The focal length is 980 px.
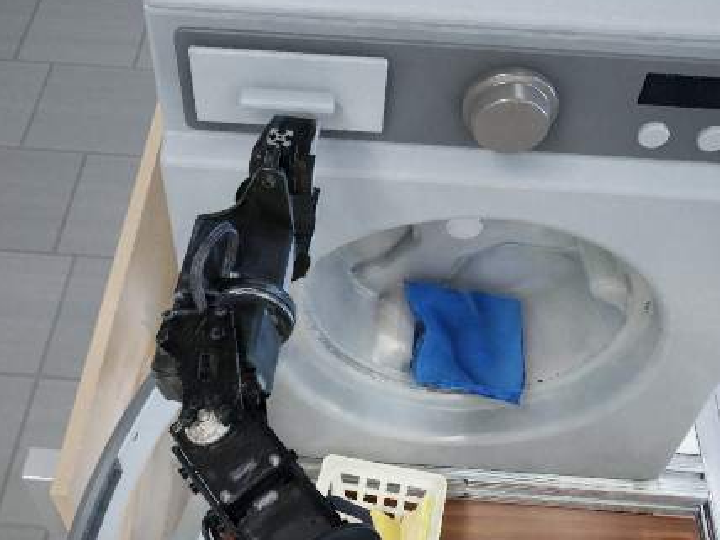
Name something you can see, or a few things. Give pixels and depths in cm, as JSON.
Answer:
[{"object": "washing machine soap drawer", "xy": [288, 88], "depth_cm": 50.7}, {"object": "washing machine dial", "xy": [522, 103], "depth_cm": 48.8}, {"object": "blue rag", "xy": [478, 350], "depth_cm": 77.9}, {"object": "white plastic basket", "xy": [399, 475], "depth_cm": 78.0}]

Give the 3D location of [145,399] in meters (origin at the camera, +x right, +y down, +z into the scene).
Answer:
(-0.108, 0.065, 0.491)

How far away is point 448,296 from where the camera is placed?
2.554 ft

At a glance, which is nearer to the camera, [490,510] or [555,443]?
[555,443]

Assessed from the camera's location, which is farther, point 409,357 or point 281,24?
point 409,357

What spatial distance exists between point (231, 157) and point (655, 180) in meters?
0.235

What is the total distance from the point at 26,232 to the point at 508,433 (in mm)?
1603

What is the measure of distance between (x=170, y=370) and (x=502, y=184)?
0.747 ft

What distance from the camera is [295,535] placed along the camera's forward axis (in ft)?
1.120

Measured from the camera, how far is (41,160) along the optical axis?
2248mm

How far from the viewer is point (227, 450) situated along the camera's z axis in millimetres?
365

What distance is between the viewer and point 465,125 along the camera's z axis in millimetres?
527

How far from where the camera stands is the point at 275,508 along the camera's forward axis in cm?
35.0

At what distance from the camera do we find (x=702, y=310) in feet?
2.034

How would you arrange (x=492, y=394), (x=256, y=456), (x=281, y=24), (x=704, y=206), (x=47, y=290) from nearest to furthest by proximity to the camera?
(x=256, y=456)
(x=281, y=24)
(x=704, y=206)
(x=492, y=394)
(x=47, y=290)

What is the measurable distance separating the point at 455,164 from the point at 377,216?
0.056 meters

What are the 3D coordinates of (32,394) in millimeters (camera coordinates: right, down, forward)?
(-629, 239, 1867)

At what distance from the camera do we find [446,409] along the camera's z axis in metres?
0.786
